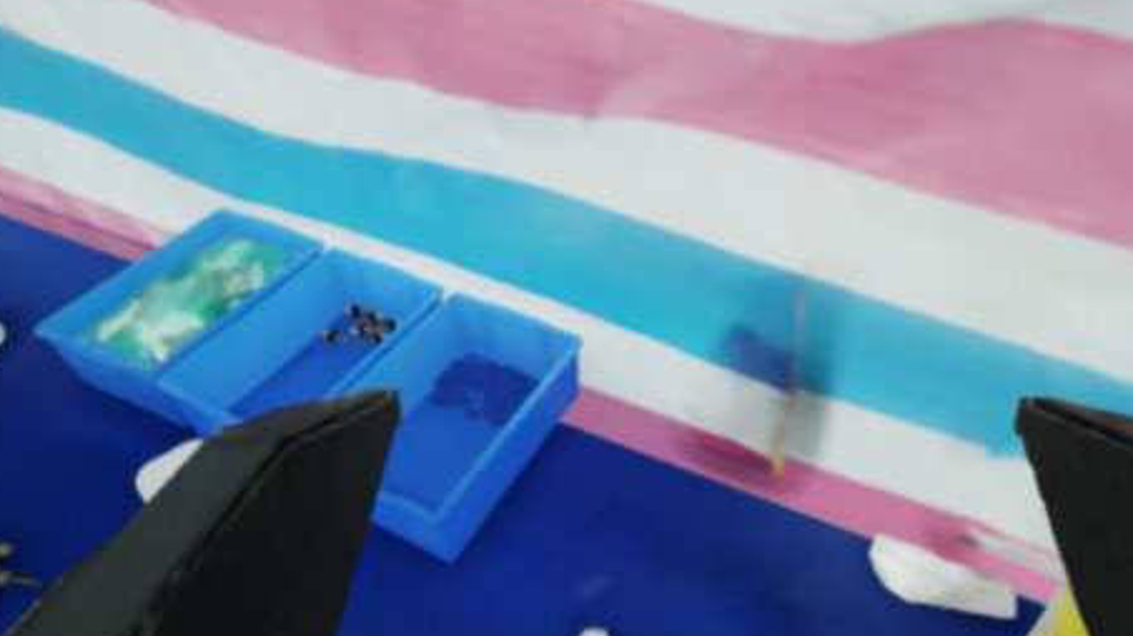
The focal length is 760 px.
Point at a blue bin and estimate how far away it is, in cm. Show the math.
Pixel: (442, 461)
Edges: (381, 358), (524, 465)
Span in pixels = √((524 - 381)² + (465 - 358)²) = 179 px
Actual span ≈ 10.0 cm
Distance = focal length × actual span / span in pixels = 760 × 10.0 / 179 = 42.5 cm
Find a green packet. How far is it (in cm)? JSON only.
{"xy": [159, 301], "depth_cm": 46.9}
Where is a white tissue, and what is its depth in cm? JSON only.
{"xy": [976, 587], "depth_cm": 37.0}
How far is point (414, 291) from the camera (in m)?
0.479
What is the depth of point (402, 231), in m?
0.492
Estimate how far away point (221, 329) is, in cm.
44.3
